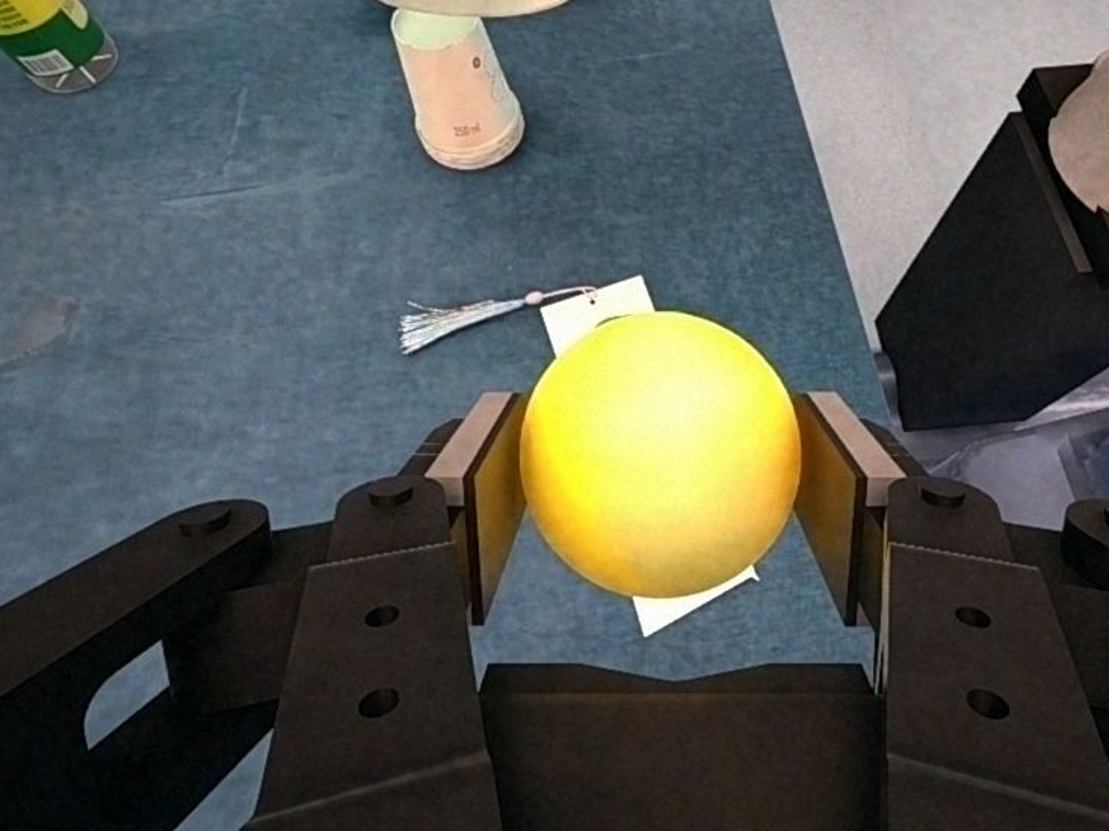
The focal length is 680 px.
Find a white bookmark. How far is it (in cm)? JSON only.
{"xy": [559, 315], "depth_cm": 43.4}
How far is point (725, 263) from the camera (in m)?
0.451
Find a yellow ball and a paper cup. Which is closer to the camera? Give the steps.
Yellow ball: pixel (676, 505), depth ≈ 9.8 cm
Paper cup: pixel (463, 91), depth ≈ 43.4 cm
Depths: 9.8 < 43.4
Answer: yellow ball
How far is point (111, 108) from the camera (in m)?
0.518
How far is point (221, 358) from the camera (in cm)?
42.4
